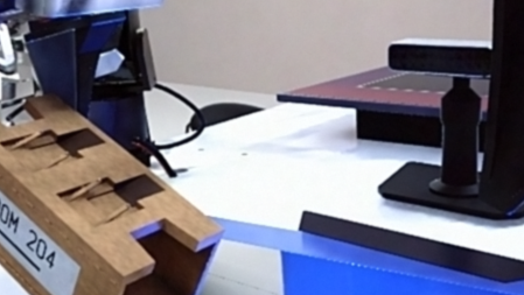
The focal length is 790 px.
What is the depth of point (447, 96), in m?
0.562
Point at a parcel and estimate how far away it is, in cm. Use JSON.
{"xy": [44, 202], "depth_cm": 34.8}
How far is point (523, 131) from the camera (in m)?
0.200
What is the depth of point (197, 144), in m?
0.818
